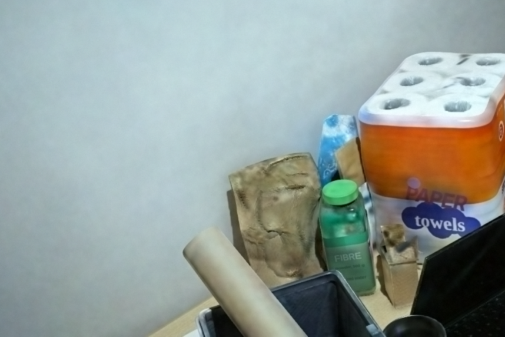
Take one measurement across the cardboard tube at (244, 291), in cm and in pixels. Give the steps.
Physical size ~ 4.5 cm
Endpoints: (223, 309), (260, 279)
Apparent size = sqrt((260 - 223)**2 + (309 - 279)**2) = 48 px
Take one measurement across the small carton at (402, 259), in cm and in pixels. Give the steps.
Physical size ~ 13.6 cm
Endpoints: (398, 223), (409, 305)
Apparent size = sqrt((409 - 398)**2 + (305 - 223)**2) = 83 px
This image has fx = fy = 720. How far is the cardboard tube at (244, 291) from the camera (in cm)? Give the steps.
Distance = focal length * physical size / apparent size = 720 * 4.5 / 48 = 67.5 cm
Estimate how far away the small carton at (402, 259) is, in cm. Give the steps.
Distance = focal length * physical size / apparent size = 720 * 13.6 / 83 = 118.0 cm
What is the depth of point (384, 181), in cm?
128.0
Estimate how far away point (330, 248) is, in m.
1.22
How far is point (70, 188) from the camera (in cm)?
110.8
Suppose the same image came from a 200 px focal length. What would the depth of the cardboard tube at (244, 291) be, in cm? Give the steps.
Distance = focal length * physical size / apparent size = 200 * 4.5 / 48 = 18.8 cm
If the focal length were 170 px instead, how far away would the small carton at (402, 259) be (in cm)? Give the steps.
Distance = focal length * physical size / apparent size = 170 * 13.6 / 83 = 27.9 cm
